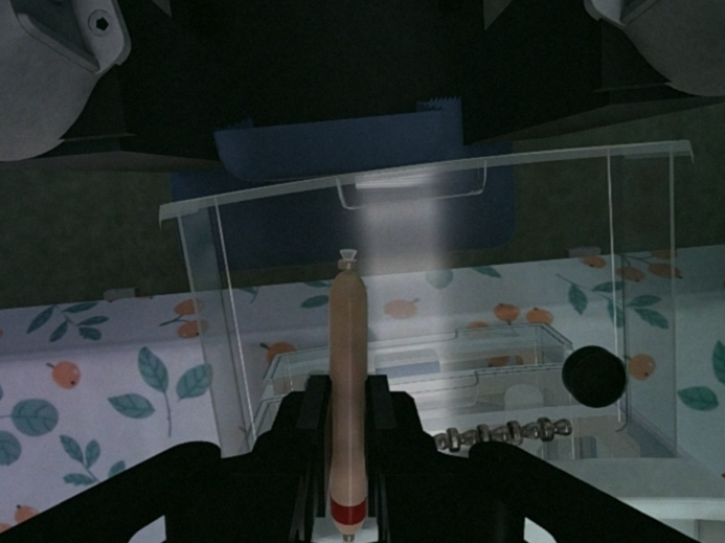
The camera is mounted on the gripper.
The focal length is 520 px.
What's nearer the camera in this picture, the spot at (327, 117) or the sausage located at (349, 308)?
sausage located at (349, 308)
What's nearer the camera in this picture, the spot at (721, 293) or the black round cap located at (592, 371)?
black round cap located at (592, 371)
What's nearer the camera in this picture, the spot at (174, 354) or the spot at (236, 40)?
spot at (174, 354)
